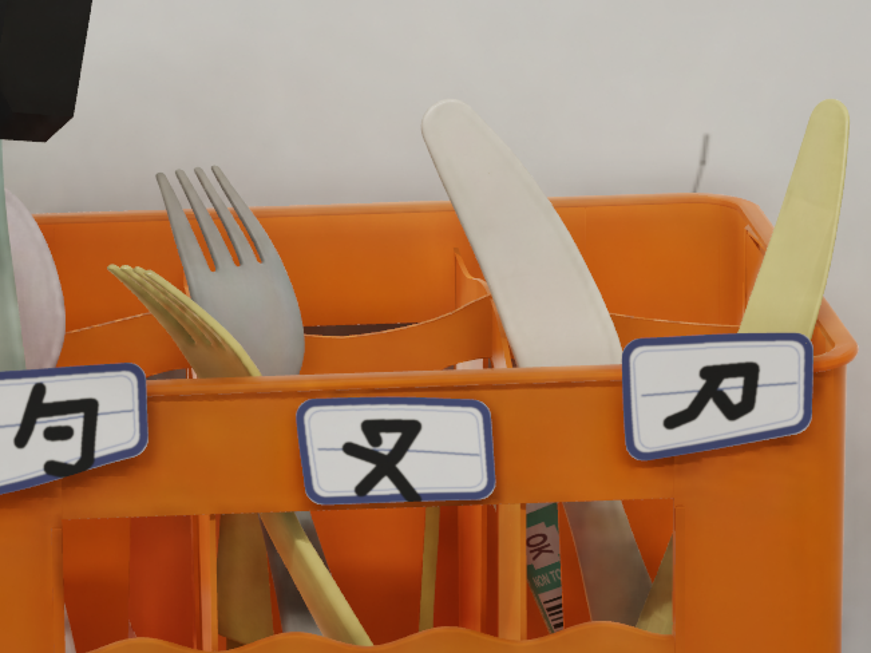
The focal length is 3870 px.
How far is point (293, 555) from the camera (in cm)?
77.5
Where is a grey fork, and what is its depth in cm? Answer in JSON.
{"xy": [256, 293], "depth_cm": 80.9}
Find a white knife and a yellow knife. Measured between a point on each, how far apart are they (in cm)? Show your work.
White knife: at (471, 154), depth ≈ 78.8 cm
Yellow knife: at (810, 212), depth ≈ 78.6 cm
Gap across the image ≈ 7.0 cm
Depth gap = 78.8 - 78.6 = 0.2 cm
Straight-line distance = √(gap across the image² + depth gap²) = √(7.0² + 0.2²) = 7.0 cm
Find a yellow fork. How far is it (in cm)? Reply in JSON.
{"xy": [185, 323], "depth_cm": 76.3}
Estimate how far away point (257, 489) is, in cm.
75.8
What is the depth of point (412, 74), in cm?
90.9
